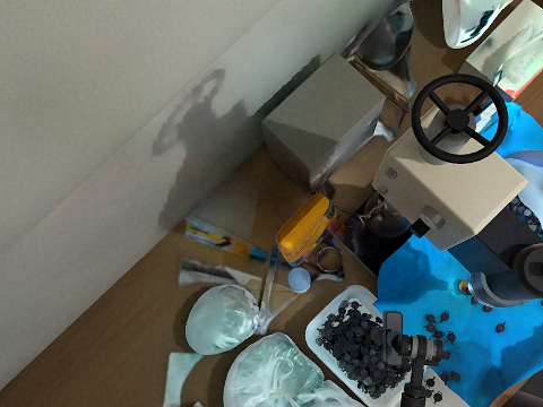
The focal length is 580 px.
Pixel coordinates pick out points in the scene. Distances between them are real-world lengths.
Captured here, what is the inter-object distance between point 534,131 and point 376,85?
52.4cm

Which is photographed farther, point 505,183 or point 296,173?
point 296,173

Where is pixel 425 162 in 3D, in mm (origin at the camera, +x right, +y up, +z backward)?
(297, 79, -1119)

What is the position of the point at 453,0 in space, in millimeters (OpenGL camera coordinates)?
(588, 658, -1888)

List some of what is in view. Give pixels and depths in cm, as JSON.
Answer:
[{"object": "small black disc", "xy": [405, 366], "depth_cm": 177.2}, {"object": "yellow bag", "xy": [295, 241], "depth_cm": 169.1}, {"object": "grey box", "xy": [312, 141], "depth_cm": 161.1}, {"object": "pale green plastic bag", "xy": [291, 372], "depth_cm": 176.7}]

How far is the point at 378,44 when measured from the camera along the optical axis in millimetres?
1923

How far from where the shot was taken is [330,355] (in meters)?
1.83

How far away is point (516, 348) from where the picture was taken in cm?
172.5

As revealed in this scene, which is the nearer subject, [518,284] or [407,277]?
[518,284]

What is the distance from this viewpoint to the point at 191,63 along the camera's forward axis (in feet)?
3.96

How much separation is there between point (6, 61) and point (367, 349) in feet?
4.46

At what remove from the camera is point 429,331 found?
5.722ft

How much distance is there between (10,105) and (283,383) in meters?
1.20

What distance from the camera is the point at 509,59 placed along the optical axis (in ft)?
5.98

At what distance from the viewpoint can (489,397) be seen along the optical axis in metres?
1.71

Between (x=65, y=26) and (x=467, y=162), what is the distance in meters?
0.66

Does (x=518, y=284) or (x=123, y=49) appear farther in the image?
(x=518, y=284)

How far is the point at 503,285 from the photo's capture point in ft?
4.21
